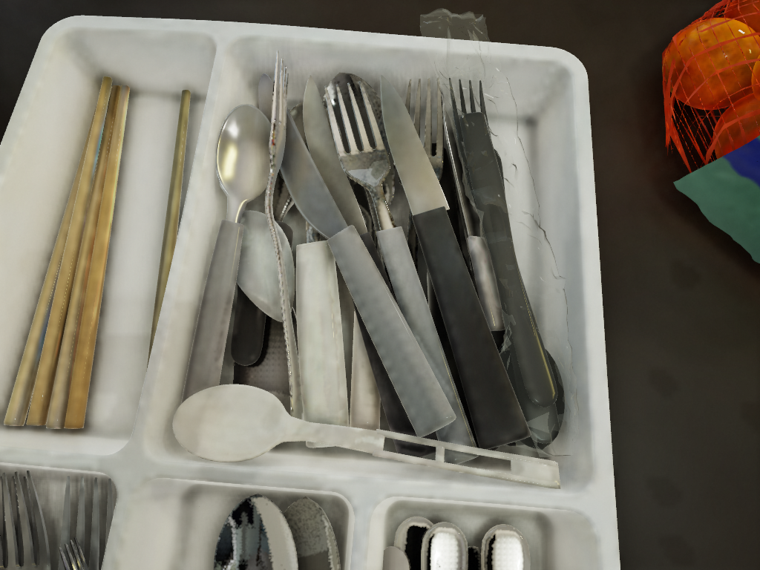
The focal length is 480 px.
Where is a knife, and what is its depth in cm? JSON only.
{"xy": [488, 383], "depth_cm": 20.8}
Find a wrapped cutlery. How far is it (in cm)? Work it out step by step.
Pixel: (487, 122)
Endpoints: (460, 14), (562, 455)
Size in pixels = √((562 − 460)² + (455 − 14)²) = 453 px
Real size ≈ 21.4 cm
Depth = focal length × real size / size in pixels = 480 × 21.4 / 453 = 22.7 cm
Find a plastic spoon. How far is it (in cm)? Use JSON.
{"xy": [233, 422], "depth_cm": 21.0}
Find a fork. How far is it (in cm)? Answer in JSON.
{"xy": [94, 539], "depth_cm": 20.9}
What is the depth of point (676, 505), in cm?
22.6
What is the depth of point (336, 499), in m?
0.221
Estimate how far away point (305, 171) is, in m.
0.248
